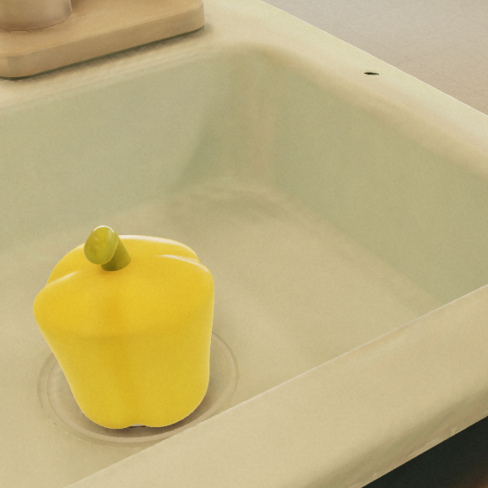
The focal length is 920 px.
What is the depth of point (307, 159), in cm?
34.8
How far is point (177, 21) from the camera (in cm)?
34.5
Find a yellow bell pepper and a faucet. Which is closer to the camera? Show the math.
Yellow bell pepper: at (137, 358), depth ≈ 24.9 cm
Faucet: at (17, 47), depth ≈ 32.0 cm
Comparison: 24.9 < 32.0
Answer: yellow bell pepper
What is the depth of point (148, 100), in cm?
33.8
